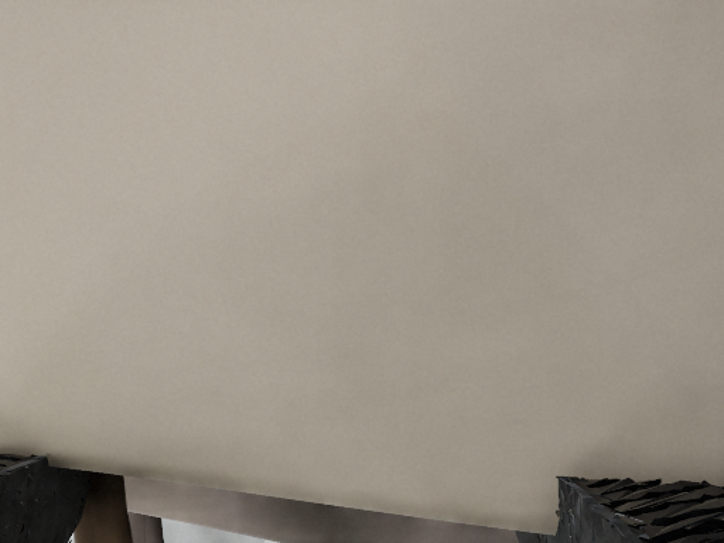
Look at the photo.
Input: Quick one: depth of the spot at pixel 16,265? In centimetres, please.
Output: Estimated at 11 centimetres.
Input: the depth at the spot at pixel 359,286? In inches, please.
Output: Its depth is about 4 inches.
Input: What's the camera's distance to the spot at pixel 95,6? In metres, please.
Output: Around 0.12 metres.
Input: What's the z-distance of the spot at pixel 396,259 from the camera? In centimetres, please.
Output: Looks like 10 centimetres.
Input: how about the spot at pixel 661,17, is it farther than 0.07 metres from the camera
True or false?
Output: True
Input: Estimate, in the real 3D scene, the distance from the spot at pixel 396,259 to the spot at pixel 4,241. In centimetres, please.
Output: About 6 centimetres apart.
